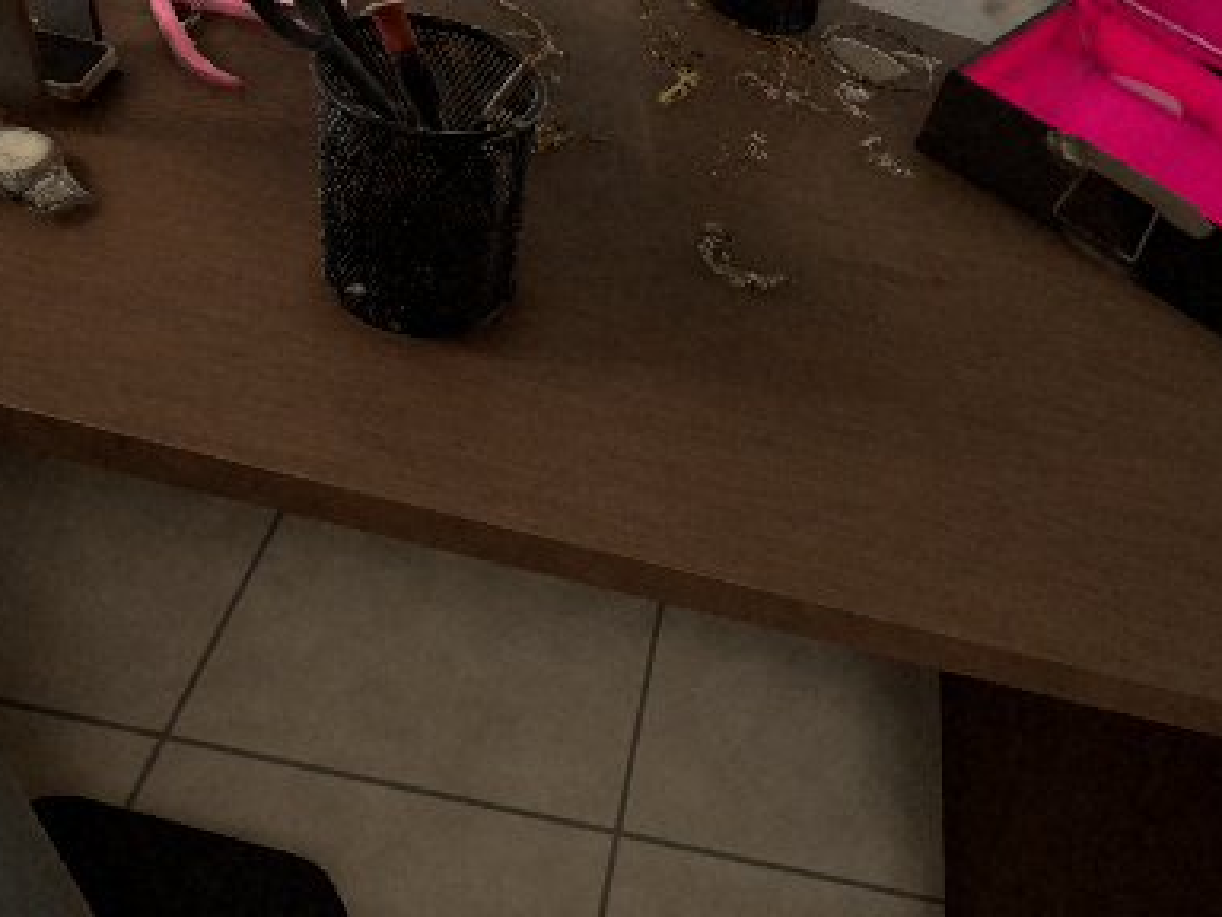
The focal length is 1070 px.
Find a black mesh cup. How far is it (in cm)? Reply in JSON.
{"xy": [367, 256], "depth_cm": 41.5}
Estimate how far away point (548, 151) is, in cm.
55.2
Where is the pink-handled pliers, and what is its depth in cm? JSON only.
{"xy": [195, 58], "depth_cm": 51.3}
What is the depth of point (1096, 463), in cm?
50.3
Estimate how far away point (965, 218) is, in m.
0.612
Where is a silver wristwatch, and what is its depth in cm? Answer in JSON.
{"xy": [39, 183], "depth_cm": 43.4}
